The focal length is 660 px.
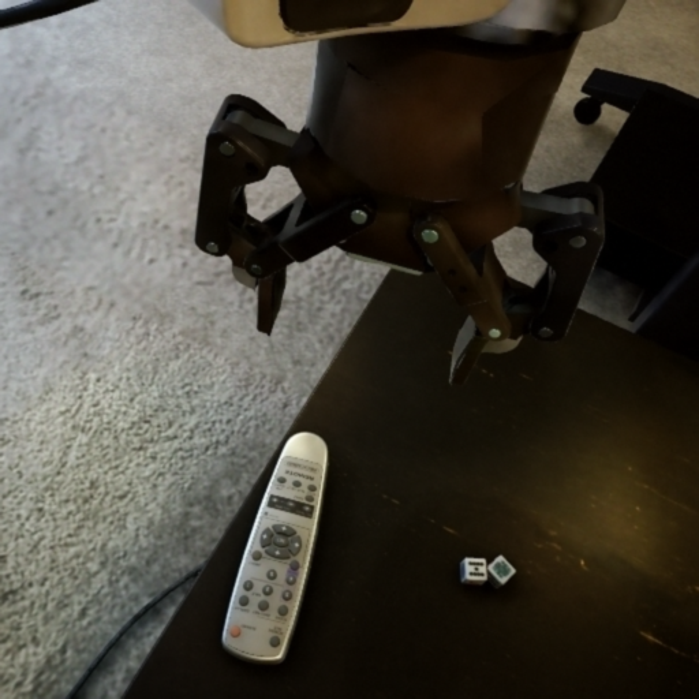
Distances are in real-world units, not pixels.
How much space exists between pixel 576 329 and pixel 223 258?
2.209 feet

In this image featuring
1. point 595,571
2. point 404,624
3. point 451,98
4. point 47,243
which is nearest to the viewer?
point 451,98

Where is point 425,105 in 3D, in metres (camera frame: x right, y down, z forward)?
(0.020, -0.064, 0.173)

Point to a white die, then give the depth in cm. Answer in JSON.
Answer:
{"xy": [493, 571], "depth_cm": 48.8}

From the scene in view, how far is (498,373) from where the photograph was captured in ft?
1.96

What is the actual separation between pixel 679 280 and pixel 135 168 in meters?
0.93

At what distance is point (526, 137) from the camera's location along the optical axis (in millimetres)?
193

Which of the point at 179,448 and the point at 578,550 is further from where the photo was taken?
the point at 179,448

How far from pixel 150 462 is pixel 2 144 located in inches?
27.57

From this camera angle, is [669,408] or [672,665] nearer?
[672,665]

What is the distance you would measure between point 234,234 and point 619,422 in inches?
17.47

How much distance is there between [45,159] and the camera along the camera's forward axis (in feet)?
3.93

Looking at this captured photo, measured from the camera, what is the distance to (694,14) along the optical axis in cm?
168.8

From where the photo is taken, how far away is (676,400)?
23.72 inches

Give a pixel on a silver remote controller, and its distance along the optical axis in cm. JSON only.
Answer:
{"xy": [280, 537], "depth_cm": 47.8}

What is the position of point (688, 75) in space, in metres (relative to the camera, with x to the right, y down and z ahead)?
(0.803, -0.648, 1.559)

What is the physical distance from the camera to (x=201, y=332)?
104.8cm

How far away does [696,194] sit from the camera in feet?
3.60

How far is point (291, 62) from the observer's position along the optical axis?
1.42m
